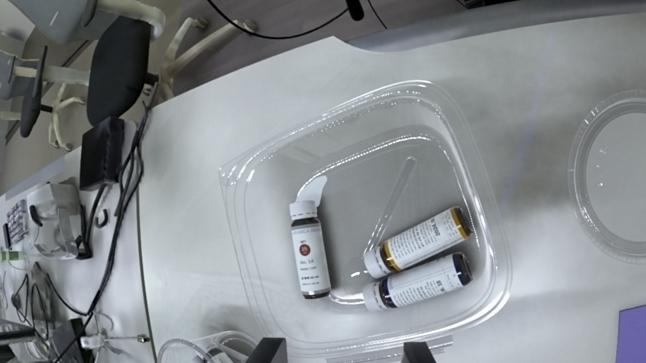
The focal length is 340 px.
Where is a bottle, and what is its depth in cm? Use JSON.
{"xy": [413, 246], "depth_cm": 22.7}
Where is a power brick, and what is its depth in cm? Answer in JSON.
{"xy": [95, 150], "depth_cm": 42.1}
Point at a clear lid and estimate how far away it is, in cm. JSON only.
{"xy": [640, 158], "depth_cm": 19.0}
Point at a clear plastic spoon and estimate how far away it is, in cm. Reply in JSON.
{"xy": [356, 285], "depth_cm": 26.3}
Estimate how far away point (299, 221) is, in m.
0.265
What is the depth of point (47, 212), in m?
0.440
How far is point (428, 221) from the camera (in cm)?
23.2
